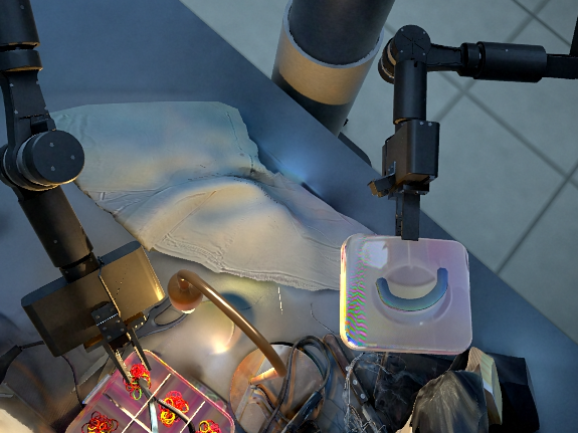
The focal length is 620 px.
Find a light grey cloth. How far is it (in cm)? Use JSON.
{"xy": [144, 177], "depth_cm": 100.3}
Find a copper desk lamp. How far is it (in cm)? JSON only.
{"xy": [248, 403], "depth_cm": 93.0}
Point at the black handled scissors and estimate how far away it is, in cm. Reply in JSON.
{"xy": [140, 334], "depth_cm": 93.2}
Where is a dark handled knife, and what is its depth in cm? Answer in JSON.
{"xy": [363, 399], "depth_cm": 95.0}
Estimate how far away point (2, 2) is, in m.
0.625
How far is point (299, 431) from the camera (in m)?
0.929
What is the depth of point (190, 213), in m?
1.003
